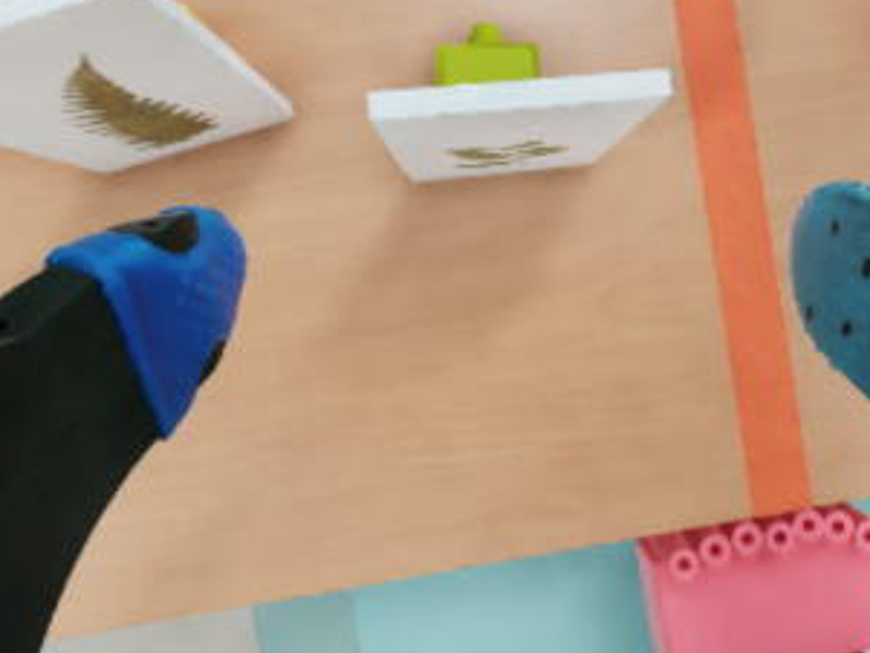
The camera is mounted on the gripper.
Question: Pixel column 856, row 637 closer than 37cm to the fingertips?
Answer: yep

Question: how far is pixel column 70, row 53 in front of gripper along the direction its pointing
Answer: ~5.1cm

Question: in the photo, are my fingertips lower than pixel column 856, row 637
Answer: nope

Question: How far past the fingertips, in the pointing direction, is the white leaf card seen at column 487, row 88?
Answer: ~4.0cm

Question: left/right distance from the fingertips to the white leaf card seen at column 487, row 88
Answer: left by 0.3cm

